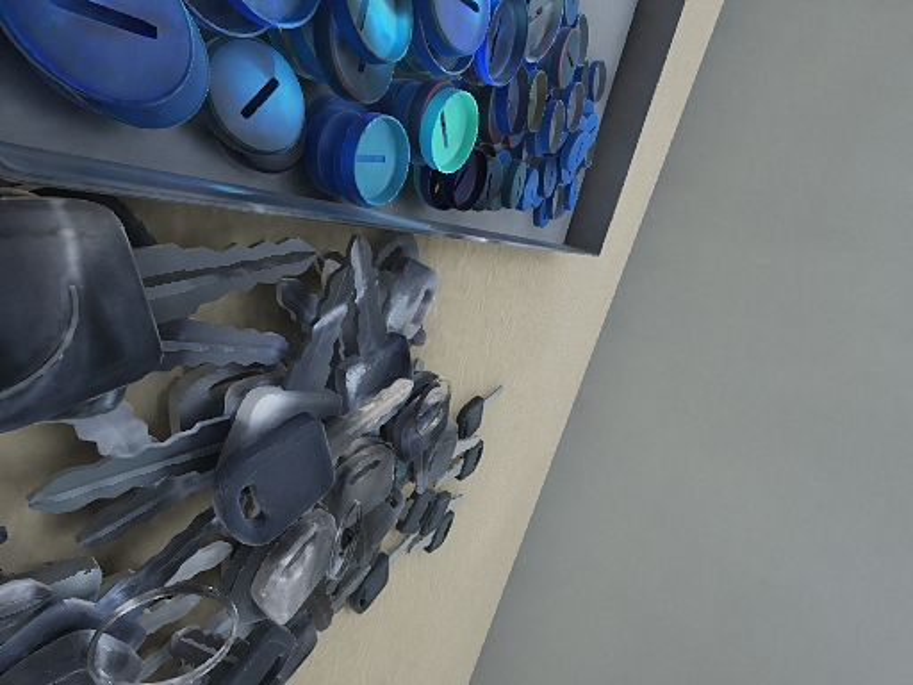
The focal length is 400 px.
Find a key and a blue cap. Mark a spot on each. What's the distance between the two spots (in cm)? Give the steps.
Key: at (50, 621), depth ≈ 6.6 cm
Blue cap: at (371, 184), depth ≈ 8.9 cm
Gap in the image plane ≈ 9.5 cm
Depth gap = 8.9 - 6.6 = 2.3 cm
Total distance = √(gap in the image plane² + depth gap²) = √(9.5² + 2.3²) = 9.8 cm
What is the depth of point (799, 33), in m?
0.45
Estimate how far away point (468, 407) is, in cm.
22.4
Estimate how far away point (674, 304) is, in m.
0.54
